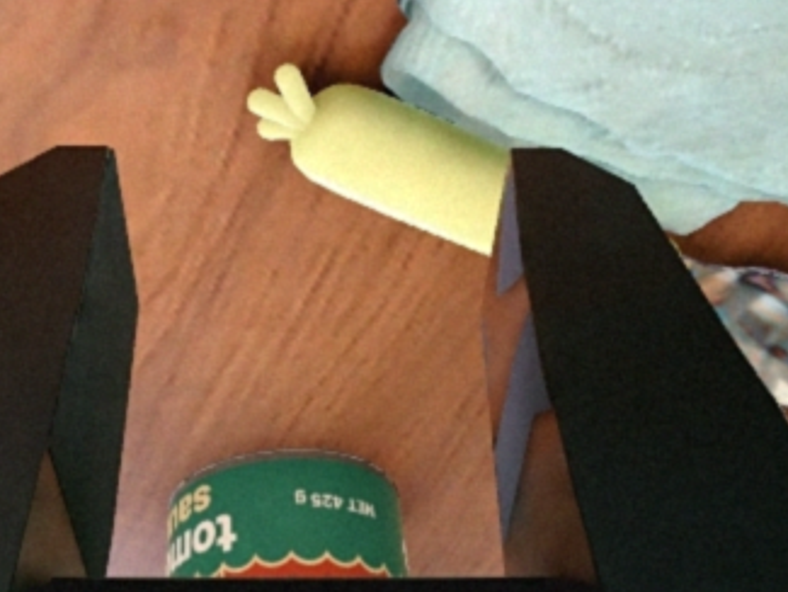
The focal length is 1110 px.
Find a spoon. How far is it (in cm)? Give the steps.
Location: (430, 171)
Opposite edges: (358, 201), (400, 102)
Apparent span = √((400 - 358)² + (201 - 102)²) = 108 px
Real span ≈ 2.0 cm
Distance = focal length · real span / apparent span = 1110 · 2.0 / 108 = 20.6 cm
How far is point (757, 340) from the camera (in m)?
0.251
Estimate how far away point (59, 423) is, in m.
0.078
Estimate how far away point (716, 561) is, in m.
0.069
